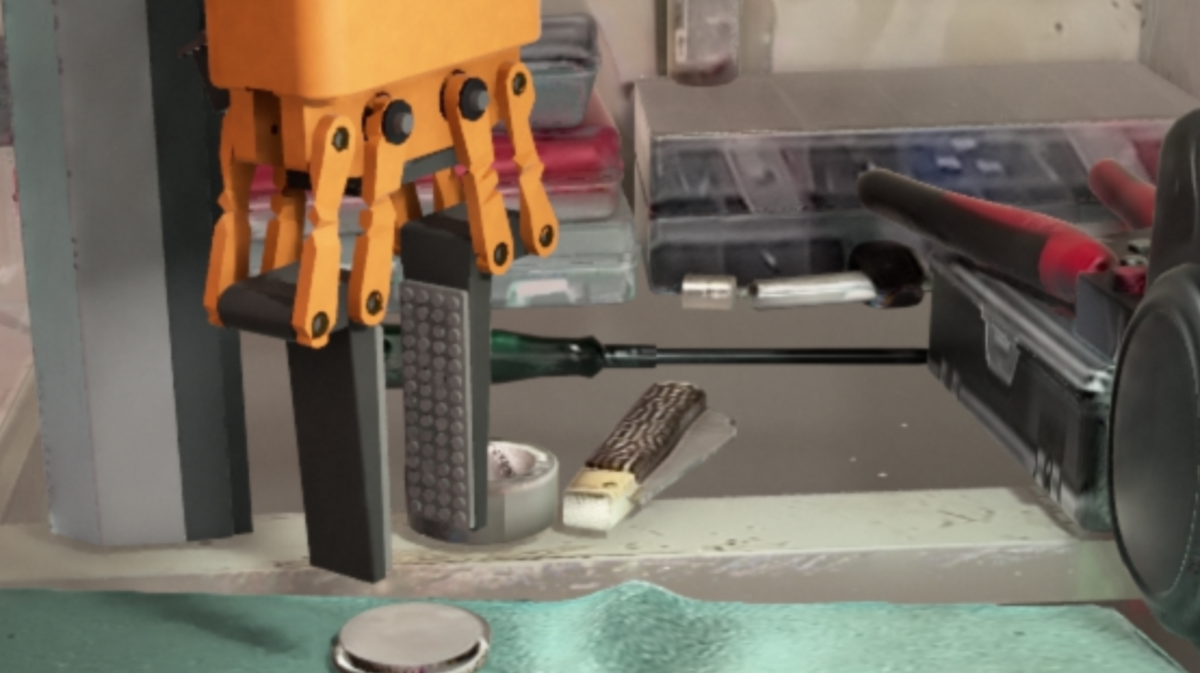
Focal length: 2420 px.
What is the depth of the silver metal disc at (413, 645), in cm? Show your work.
True size ≈ 4.0 cm
Edges: (334, 645), (491, 645)
Size in the image = 491 − 334 = 157 px
Depth = focal length × true size / size in the image = 2420 × 4.0 / 157 = 61.7 cm
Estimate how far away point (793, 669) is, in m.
0.597
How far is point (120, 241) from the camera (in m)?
0.669
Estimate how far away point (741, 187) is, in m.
0.899
